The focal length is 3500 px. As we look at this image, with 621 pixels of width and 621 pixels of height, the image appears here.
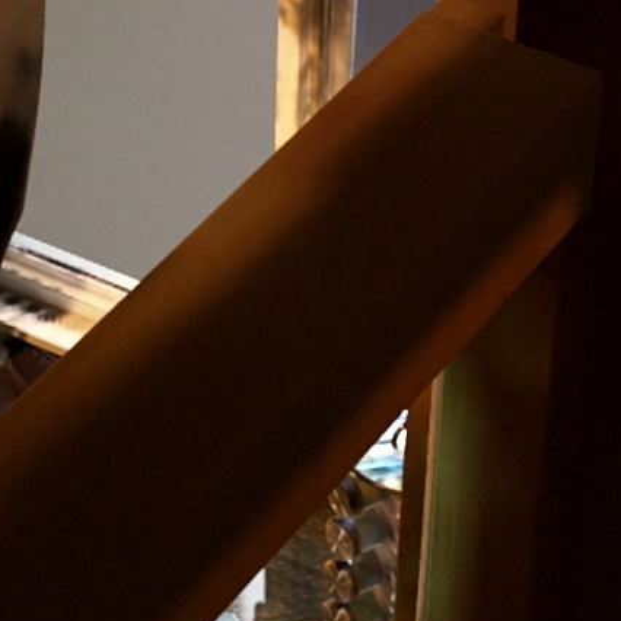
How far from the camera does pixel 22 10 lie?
12.226ft

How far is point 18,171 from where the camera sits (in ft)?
12.690

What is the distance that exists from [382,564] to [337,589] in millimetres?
53

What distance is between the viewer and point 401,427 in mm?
3529

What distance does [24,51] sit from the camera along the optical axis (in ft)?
12.339

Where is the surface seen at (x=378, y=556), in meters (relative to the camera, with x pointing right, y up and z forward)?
(0.070, -0.254, 3.615)

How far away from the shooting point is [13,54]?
148.05 inches

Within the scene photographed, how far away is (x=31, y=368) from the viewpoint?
4111mm

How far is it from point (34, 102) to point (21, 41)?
0.262 feet

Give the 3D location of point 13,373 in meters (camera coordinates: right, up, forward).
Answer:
(-0.348, -0.074, 4.099)

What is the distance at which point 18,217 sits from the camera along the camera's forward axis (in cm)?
388.6

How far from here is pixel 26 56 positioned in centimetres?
376.5

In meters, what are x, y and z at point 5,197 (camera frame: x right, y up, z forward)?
(-0.341, 0.126, 3.898)

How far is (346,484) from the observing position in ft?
11.561
